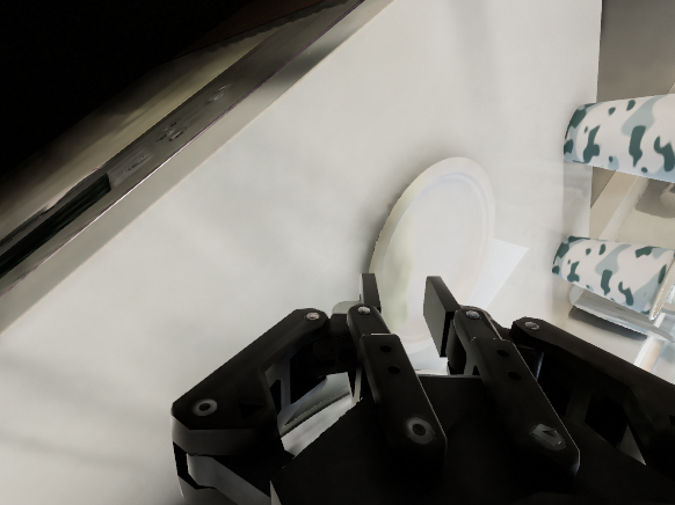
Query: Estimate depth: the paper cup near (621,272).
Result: 401 mm.
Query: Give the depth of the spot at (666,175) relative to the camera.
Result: 312 mm.
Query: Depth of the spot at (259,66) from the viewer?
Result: 238 mm.
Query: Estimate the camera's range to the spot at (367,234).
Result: 217 mm.
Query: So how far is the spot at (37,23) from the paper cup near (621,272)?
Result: 1084 mm.
